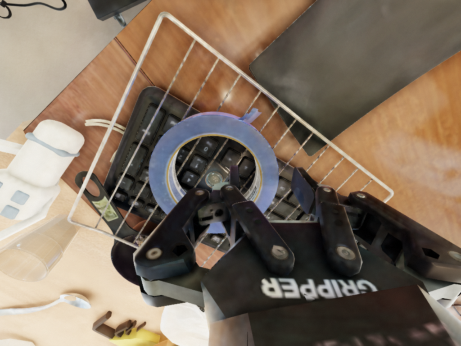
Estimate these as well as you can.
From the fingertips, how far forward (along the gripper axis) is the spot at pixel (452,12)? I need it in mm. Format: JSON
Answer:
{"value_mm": 36}
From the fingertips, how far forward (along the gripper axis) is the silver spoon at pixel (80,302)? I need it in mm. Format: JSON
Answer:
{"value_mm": 42}
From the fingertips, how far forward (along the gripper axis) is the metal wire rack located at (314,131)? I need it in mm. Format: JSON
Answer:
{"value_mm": 15}
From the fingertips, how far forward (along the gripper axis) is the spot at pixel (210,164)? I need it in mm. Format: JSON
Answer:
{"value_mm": 13}
